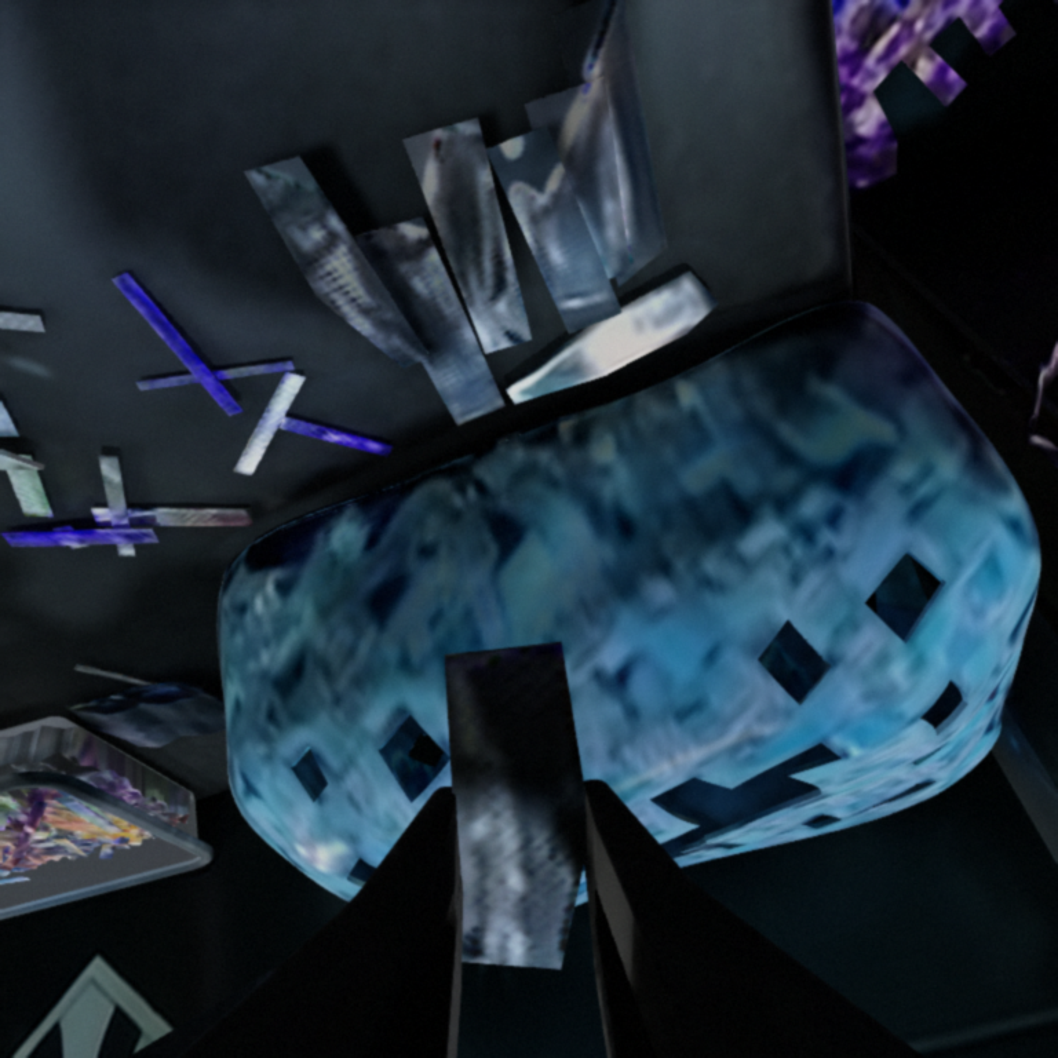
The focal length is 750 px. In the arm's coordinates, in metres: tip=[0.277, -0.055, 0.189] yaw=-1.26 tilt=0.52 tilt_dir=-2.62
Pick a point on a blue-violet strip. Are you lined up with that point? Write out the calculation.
Blue-violet strip: at (178, 342)
Going straight down, the gripper lands at: (442, 323)
Offset right in the picture ~ -0.064 m
Offset up in the picture ~ 0.003 m
Picture right, in the arm's axes = (cos(yaw), sin(yaw)) = (cos(-1.26), sin(-1.26)) = (0.306, -0.952)
Picture up, in the arm's axes = (-sin(yaw), cos(yaw)) = (0.952, 0.306)
Move = offset right * picture right + offset up * picture up = -0.064 * (0.306, -0.952) + 0.003 * (0.952, 0.306) = (-0.017, 0.062) m
Goal = tip + move = (0.277, -0.055) + (-0.017, 0.062) = (0.260, 0.007) m
Length of the move = sqrt((-0.017)**2 + 0.062**2) = 0.064 m
Lined up (within 0.02 m)? 0.064 >= 0.02, so no
